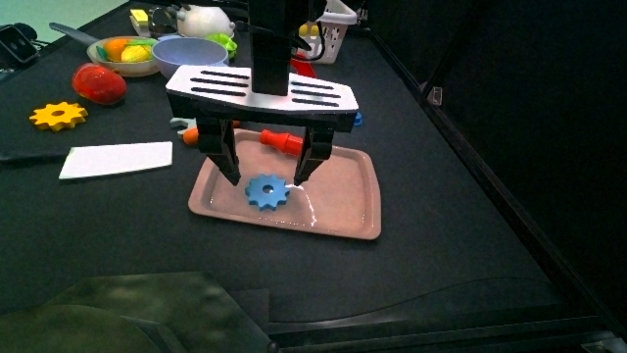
<question>What's the distance to point <439, 186> from the camera position?</question>
<answer>349mm</answer>
<question>What's the distance to the white toy cleaver at <77, 169> from the camera position?</question>
<answer>257mm</answer>
<question>What's the distance to the blue gear at <278, 188> from the camera position?</question>
<answer>280mm</answer>
<question>What's the distance to point <62, 263> from the camera position?</question>
<answer>201mm</answer>
<question>What's the distance to point <379, 140> from the camera position?</question>
<answer>402mm</answer>
<question>What's the distance to point <290, 138> from the camera position?</question>
<answer>318mm</answer>
<question>does point <255, 113> sit closer to the lens than point <44, 324> does</question>
<answer>no</answer>
